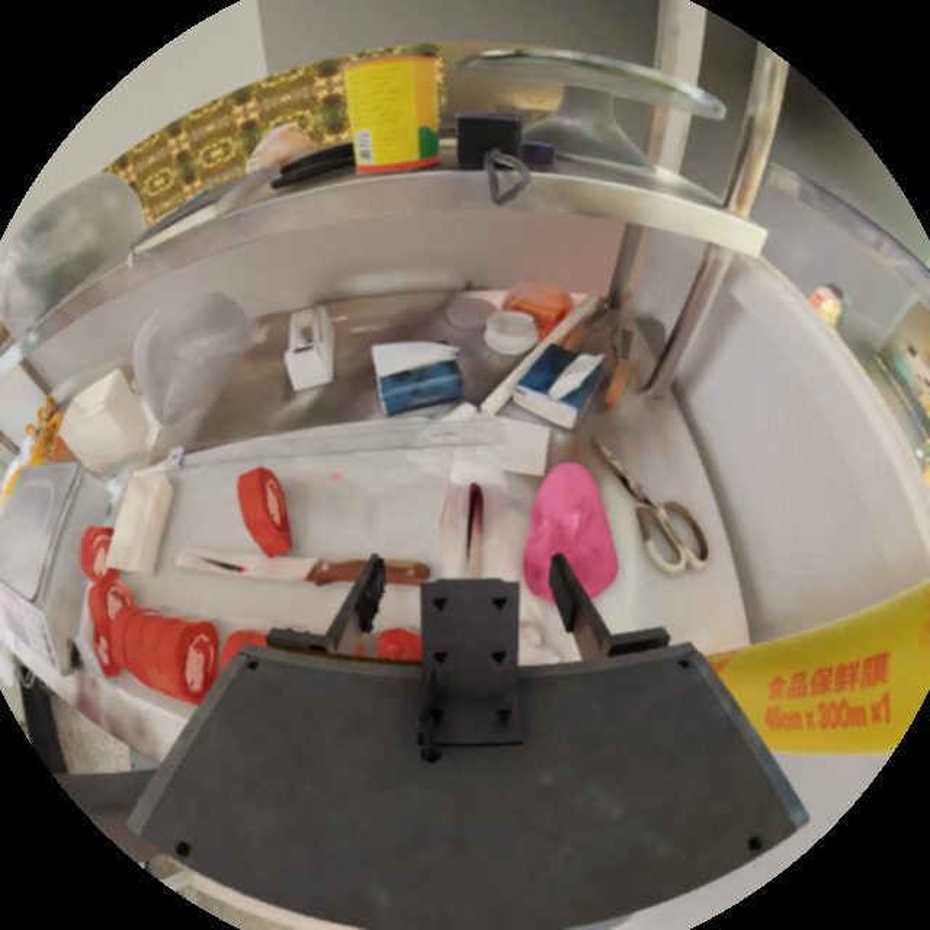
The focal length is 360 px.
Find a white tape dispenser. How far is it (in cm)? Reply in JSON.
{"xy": [302, 364], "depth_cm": 46.3}
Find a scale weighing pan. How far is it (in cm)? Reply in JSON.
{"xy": [63, 481], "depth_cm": 28.9}
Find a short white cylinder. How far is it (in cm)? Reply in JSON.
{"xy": [518, 337], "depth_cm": 49.7}
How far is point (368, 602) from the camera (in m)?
0.16
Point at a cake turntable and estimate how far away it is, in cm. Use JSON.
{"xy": [577, 128], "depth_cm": 24.6}
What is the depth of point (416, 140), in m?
0.19
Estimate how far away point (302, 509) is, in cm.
38.6
